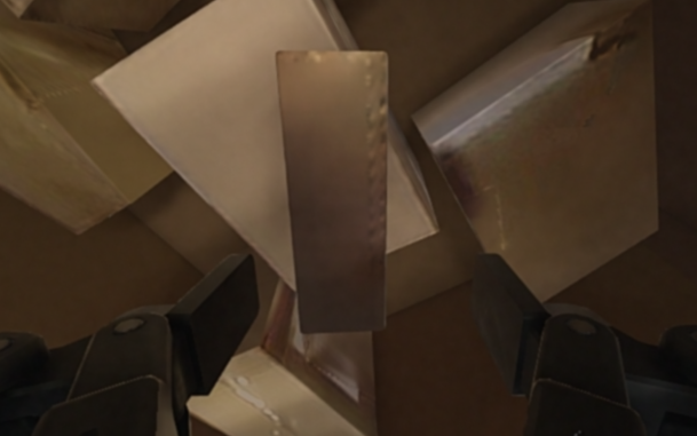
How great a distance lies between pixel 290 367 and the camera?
28.8 centimetres

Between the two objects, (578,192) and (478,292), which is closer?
(478,292)

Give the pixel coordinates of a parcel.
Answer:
(349,252)

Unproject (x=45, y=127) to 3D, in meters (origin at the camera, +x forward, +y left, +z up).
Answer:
(0.258, 0.209, 0.062)

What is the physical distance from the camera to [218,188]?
0.834ft

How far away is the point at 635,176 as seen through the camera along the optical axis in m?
0.281

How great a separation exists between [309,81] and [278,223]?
0.484 feet

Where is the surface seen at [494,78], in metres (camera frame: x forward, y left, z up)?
(0.291, -0.133, 0.124)

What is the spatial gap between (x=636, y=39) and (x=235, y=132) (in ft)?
0.972

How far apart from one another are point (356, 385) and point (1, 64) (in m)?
0.396

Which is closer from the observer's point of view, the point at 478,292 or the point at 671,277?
the point at 478,292

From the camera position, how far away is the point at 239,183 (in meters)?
0.252

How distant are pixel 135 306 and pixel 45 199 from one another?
5.63 inches

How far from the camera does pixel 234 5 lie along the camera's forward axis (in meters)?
0.199

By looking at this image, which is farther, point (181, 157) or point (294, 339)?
point (294, 339)

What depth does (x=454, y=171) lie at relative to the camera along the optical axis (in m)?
0.285

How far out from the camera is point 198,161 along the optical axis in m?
0.245

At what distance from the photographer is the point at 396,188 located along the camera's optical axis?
0.250 m
